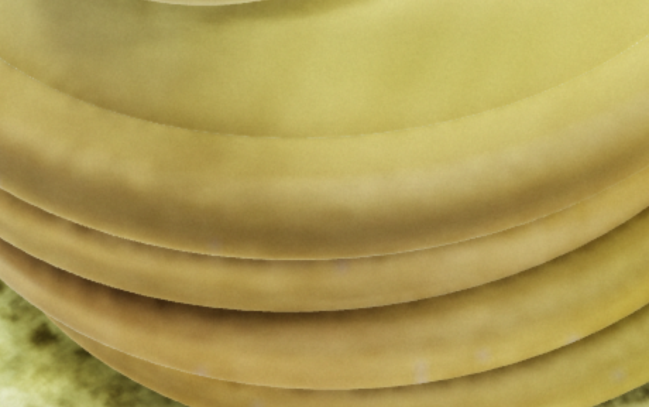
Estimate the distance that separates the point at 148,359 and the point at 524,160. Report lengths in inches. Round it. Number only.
3
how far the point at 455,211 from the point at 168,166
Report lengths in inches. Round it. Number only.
2
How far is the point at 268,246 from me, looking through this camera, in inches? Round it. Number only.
14
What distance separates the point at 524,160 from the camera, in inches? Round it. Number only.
14
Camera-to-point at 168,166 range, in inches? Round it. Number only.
14
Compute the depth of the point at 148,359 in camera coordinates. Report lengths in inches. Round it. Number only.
16
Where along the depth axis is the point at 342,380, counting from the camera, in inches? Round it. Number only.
16
